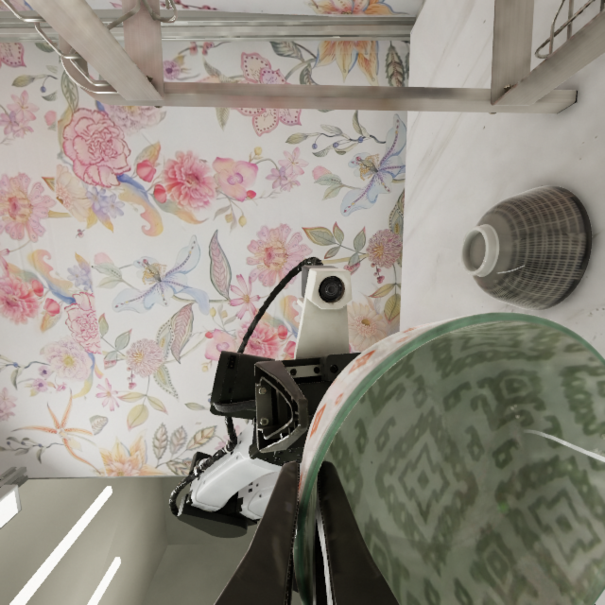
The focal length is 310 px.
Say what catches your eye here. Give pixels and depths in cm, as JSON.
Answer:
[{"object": "dark grey bowl", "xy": [506, 250], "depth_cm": 26.2}, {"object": "silver metal dish rack", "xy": [104, 52], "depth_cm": 18.6}]

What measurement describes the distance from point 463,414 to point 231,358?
229 millimetres

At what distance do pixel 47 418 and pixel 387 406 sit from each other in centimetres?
98.9

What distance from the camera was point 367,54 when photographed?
65.7cm

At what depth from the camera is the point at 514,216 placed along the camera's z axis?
260mm

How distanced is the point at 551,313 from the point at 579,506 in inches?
8.52

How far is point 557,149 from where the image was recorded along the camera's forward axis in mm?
267

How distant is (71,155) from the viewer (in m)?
0.683

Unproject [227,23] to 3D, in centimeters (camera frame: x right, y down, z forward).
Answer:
(-15.3, -57.0, 62.6)

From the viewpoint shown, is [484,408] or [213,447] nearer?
[484,408]

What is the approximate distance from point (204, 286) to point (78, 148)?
15.93 inches

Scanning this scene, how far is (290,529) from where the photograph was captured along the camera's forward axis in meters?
0.065

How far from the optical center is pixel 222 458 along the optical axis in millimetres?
429

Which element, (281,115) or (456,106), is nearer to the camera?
(456,106)

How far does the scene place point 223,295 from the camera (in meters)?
0.741

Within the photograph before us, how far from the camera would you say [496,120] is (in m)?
0.347

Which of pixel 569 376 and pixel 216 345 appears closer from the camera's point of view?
pixel 569 376

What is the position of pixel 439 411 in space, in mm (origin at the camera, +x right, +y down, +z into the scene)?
(60, 48, 135)
